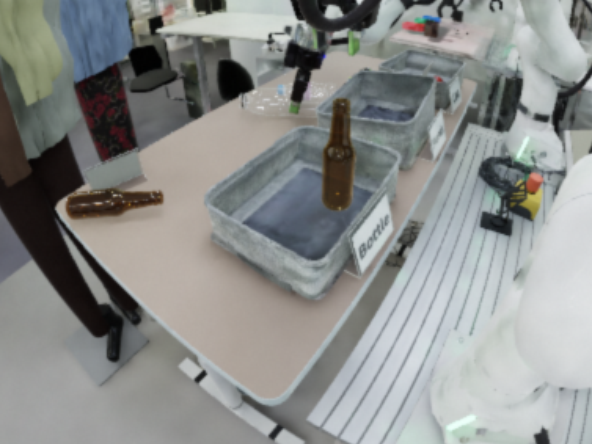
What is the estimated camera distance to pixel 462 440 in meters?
0.39

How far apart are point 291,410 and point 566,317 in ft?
3.80

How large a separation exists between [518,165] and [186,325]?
946 mm

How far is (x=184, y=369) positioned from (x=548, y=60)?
153.1 centimetres

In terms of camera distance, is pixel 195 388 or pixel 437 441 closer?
pixel 437 441

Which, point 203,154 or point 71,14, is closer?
point 203,154

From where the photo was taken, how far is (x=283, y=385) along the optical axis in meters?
0.38

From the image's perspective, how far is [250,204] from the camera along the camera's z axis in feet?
1.97

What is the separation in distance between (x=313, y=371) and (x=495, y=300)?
2.681 ft

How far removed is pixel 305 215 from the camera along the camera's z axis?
589mm

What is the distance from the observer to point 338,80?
3.459 ft

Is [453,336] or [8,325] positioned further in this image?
[8,325]

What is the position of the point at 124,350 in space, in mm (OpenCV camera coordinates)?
(-693, 553, 1268)

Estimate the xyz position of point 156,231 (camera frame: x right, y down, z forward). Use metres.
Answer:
(-0.240, 0.021, 0.571)

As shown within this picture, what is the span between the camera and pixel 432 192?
1.97m

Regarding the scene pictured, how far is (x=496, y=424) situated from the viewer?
357mm

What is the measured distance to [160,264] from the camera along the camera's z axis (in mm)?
518
